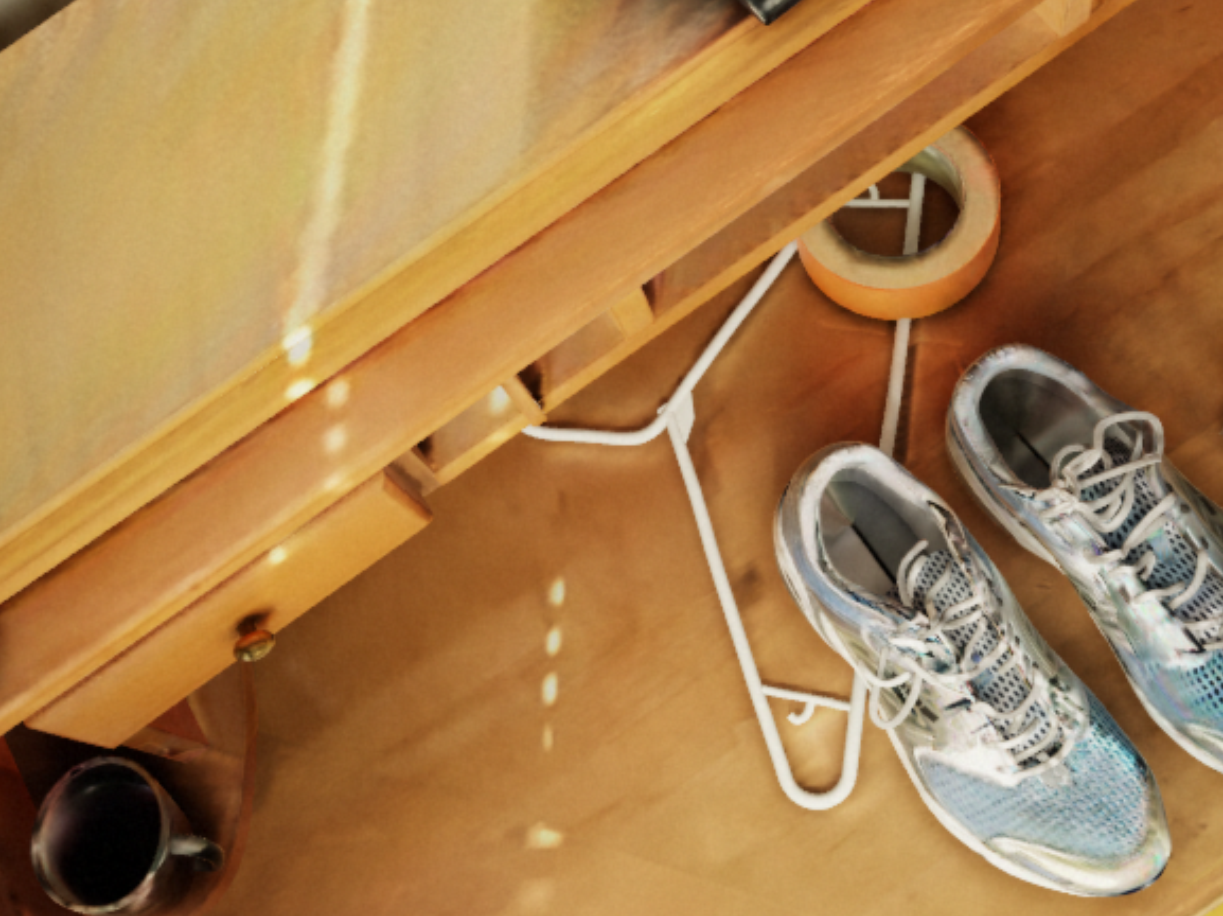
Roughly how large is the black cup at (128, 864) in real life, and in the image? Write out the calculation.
True size ~ 10.1 cm
Opposite edges: (53, 786), (173, 911)
Size in pixels = sqrt((173 - 53)**2 + (911 - 786)**2) = 173 px
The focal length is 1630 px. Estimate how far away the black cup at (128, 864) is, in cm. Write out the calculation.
Distance = focal length * true size / size in pixels = 1630 * 10.1 / 173 = 95.2 cm
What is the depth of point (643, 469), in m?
0.972
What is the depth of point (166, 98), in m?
0.640
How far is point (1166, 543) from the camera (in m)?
0.799
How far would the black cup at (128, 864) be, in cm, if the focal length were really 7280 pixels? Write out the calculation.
Distance = focal length * true size / size in pixels = 7280 * 10.1 / 173 = 425.0 cm
